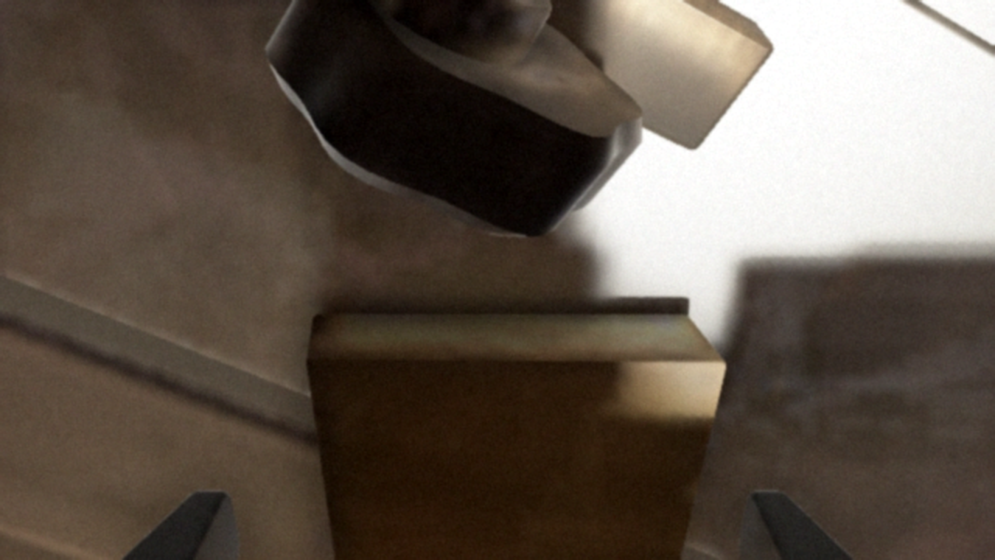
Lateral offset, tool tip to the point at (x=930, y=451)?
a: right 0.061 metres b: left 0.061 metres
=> a
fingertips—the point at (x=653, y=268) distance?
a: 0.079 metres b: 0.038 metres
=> b
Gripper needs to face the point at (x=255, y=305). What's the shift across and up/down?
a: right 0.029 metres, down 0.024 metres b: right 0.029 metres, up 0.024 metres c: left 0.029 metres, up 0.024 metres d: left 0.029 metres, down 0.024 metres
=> c
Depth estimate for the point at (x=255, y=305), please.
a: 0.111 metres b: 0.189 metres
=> a
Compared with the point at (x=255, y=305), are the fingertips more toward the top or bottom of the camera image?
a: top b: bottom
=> b
